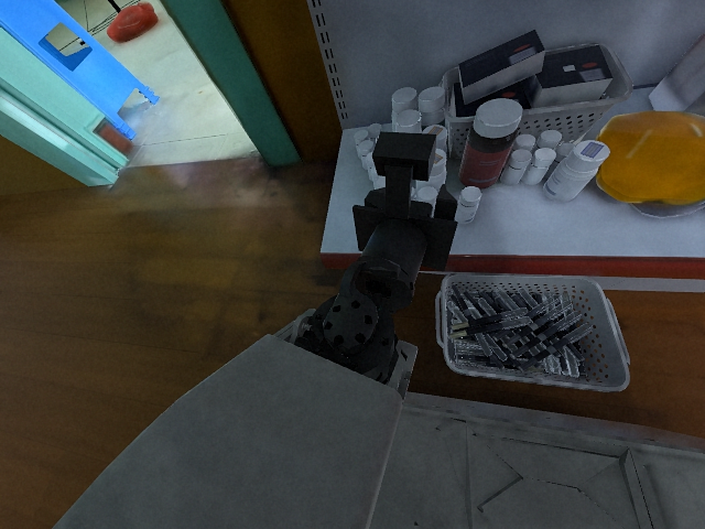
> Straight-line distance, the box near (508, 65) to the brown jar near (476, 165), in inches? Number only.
5.8
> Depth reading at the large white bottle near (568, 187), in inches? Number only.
13.6
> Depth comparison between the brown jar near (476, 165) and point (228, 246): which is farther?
point (228, 246)
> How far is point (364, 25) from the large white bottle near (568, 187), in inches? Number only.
16.5
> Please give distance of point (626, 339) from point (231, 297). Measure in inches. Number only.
33.7
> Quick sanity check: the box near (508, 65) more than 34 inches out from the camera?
no
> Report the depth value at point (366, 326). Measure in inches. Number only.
6.0
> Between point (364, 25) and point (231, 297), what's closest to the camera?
point (364, 25)
